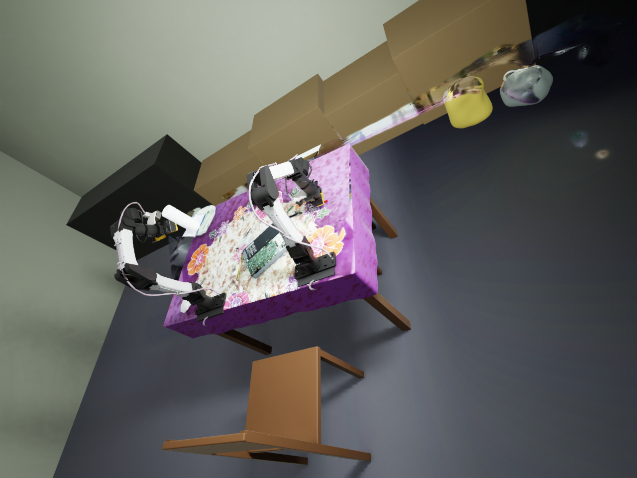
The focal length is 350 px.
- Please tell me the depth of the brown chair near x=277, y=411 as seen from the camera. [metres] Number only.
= 1.53
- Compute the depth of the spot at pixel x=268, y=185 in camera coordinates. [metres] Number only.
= 1.22
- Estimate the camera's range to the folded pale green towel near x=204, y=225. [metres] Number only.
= 2.13
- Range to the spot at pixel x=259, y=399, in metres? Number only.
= 1.62
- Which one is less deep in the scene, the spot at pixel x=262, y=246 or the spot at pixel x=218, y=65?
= spot at pixel x=262, y=246
